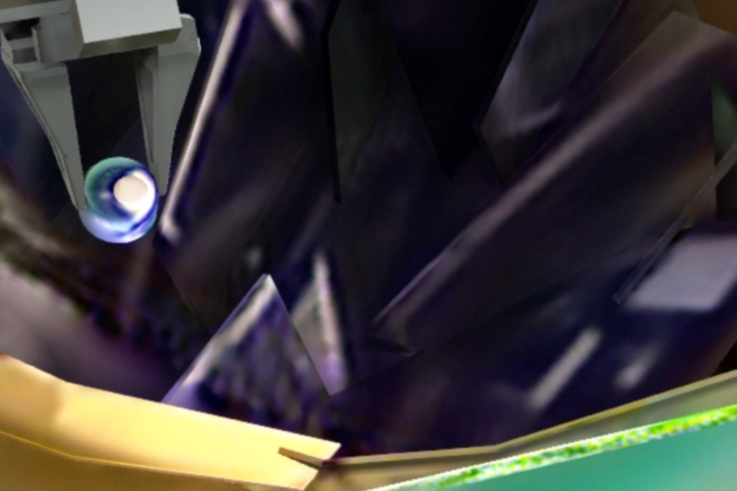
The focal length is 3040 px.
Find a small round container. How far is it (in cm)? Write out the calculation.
Location: (115, 184)
Edge pixels: (113, 242), (125, 158)
Size in pixels = √((125 − 113)² + (242 − 158)²) = 85 px
True size ≈ 3.9 cm
Distance = focal length × true size / size in pixels = 3040 × 3.9 / 85 = 139.5 cm
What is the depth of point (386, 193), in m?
1.83
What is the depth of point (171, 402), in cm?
168.5
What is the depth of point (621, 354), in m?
1.83
